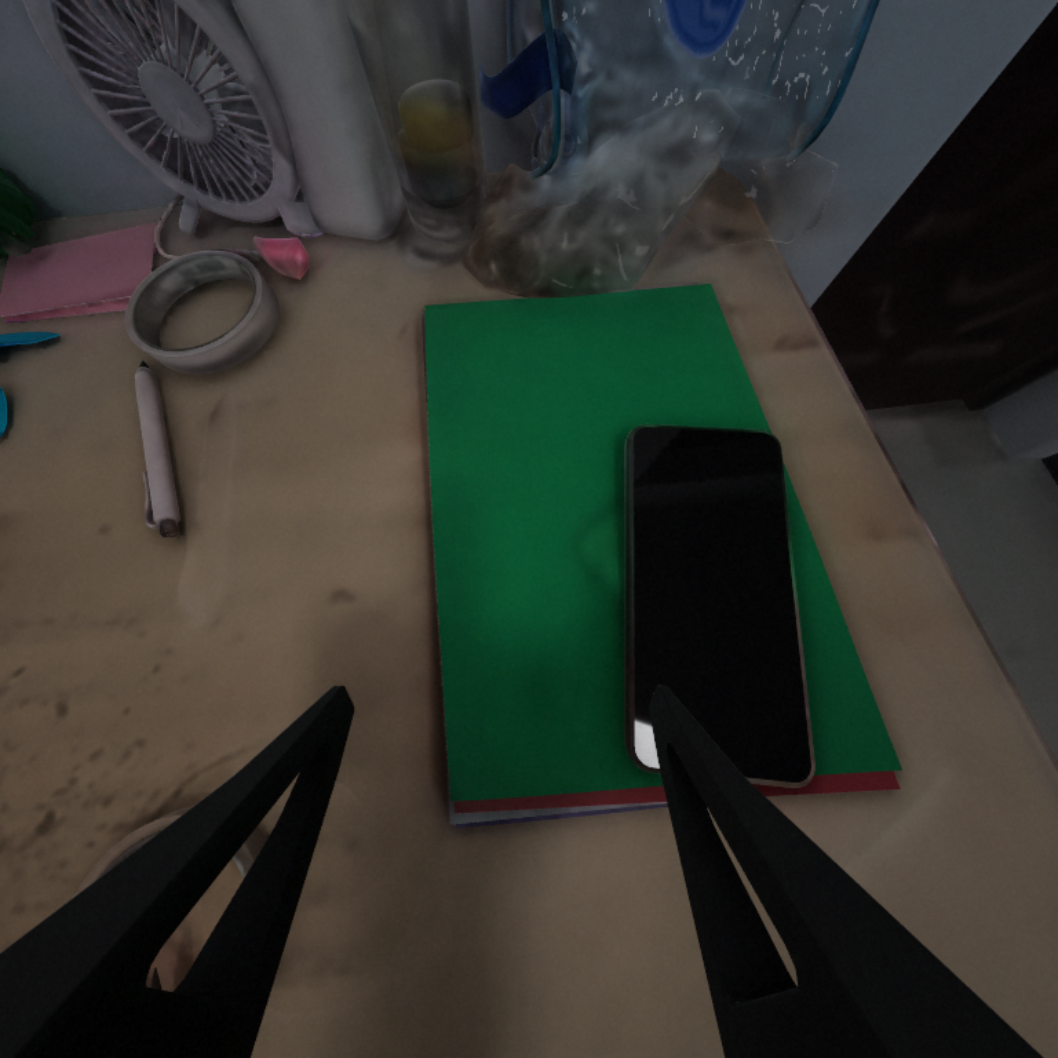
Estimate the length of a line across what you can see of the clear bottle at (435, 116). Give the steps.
Actual size: about 6.1 cm
Edges: (380, 123), (479, 112)
Size in pixels = sqrt((479 - 380)^2 + (123 - 112)^2) = 100 px
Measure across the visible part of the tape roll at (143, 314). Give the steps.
Actual size: about 9.1 cm
Edges: (156, 359), (252, 263)
Size in pixels = sqrt((252 - 156)^2 + (359 - 263)^2) = 136 px
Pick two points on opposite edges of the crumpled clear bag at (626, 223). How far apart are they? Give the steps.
Actual size: about 22.6 cm
Edges: (471, 235), (823, 209)
Size in pixels = sqrt((823 - 471)^2 + (235 - 209)^2) = 353 px
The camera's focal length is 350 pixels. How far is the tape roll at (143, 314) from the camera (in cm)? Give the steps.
Depth = focal length * actual size / size in pixels = 350 * 9.1 / 136 = 23.4 cm
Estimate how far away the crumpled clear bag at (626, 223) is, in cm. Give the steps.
Depth = focal length * actual size / size in pixels = 350 * 22.6 / 353 = 22.4 cm
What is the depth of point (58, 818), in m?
0.162
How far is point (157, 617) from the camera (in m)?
0.190
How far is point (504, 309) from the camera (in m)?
0.239
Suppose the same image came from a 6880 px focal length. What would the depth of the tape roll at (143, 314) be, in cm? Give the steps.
Depth = focal length * actual size / size in pixels = 6880 * 9.1 / 136 = 460.4 cm
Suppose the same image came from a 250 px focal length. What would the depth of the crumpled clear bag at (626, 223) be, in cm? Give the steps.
Depth = focal length * actual size / size in pixels = 250 * 22.6 / 353 = 16.0 cm
